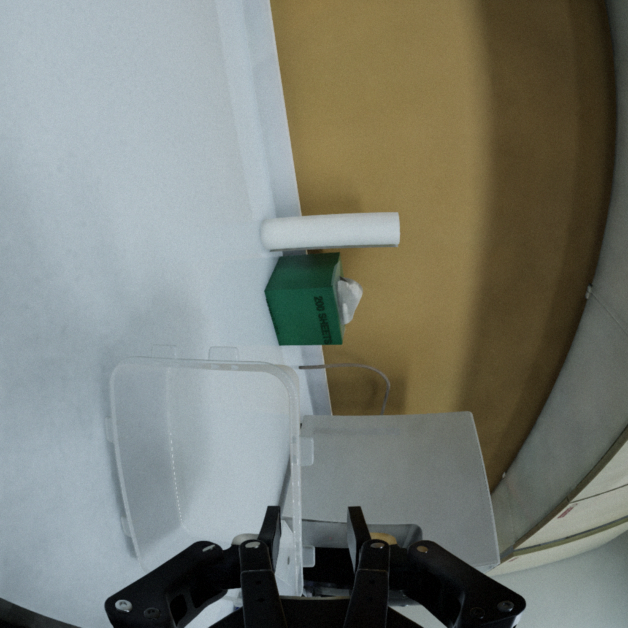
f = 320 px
In this camera frame, is the white roll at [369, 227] above or below where the gripper is pointing, i.e. should it move up or down?
A. up
B. down
A
The white roll: left or right of the hand?
A. left
B. right
B
Homework: given the wrist camera view, must the robot's hand move up or down to point directly at the tissue at [353, 297]?
A. up
B. down
A
